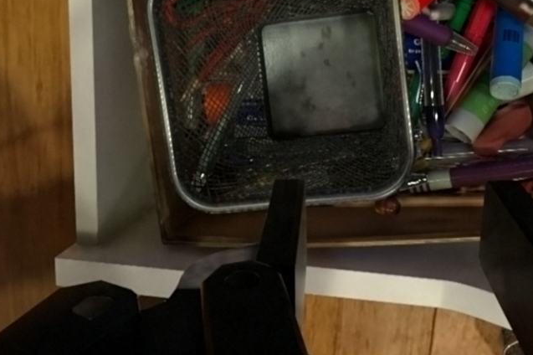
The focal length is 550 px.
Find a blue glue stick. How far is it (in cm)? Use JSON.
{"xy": [504, 42], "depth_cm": 29.5}
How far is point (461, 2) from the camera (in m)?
0.313
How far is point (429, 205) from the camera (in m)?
0.328
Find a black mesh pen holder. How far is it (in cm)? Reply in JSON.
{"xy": [324, 59], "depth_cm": 31.4}
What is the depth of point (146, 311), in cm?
8.1
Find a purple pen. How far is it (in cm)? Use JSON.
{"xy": [451, 42], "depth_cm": 30.4}
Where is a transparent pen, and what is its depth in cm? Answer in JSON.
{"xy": [432, 58], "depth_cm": 30.7}
